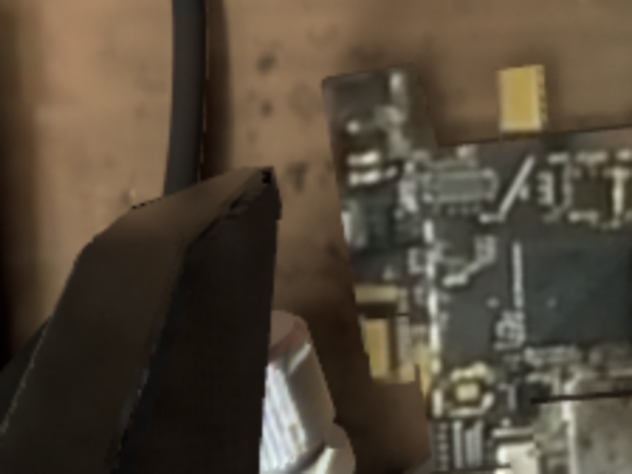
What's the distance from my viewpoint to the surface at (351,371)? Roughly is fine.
It's roughly 0.13 meters from the lens.
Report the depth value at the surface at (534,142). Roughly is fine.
It's roughly 0.11 meters from the lens.
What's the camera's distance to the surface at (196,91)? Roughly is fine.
It's 0.11 meters away.
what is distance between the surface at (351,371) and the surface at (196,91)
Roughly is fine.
approx 0.04 meters
